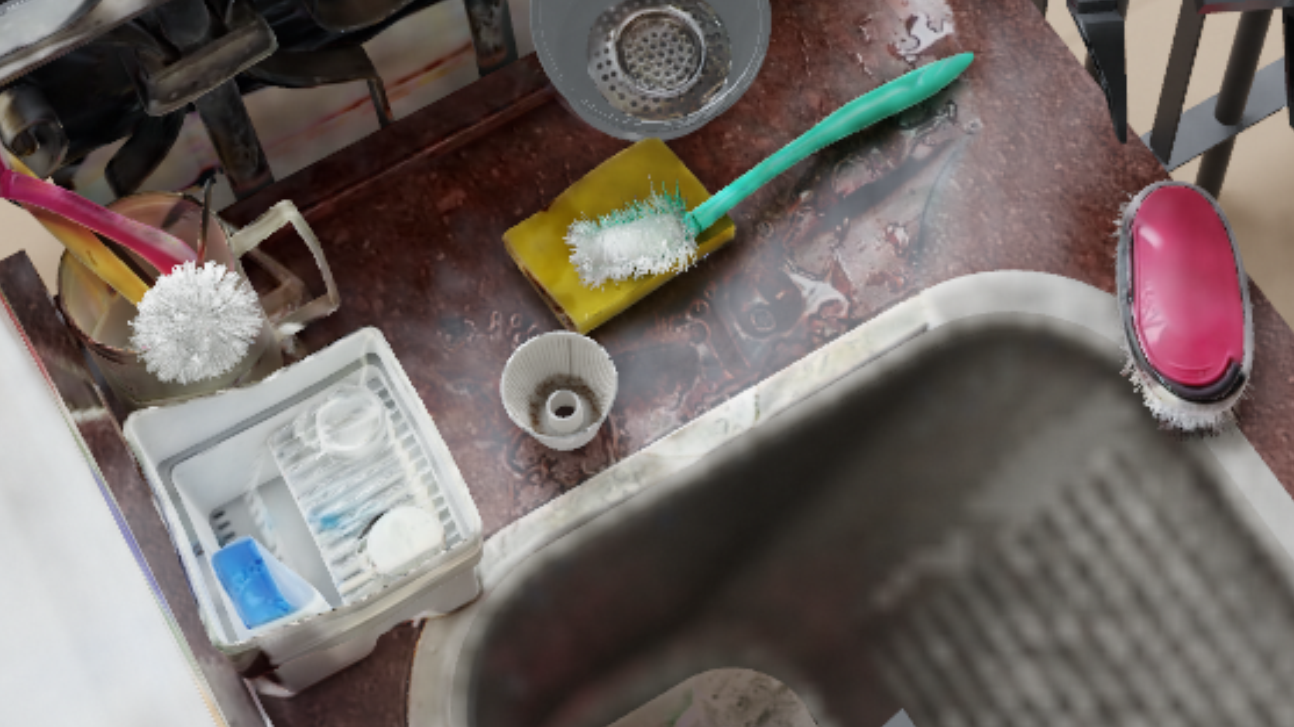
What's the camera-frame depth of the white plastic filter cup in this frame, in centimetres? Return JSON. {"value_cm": 138}
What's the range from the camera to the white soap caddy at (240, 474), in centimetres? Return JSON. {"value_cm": 134}
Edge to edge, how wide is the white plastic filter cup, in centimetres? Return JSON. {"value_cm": 6}
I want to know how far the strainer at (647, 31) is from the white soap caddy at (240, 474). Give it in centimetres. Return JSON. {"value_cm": 32}
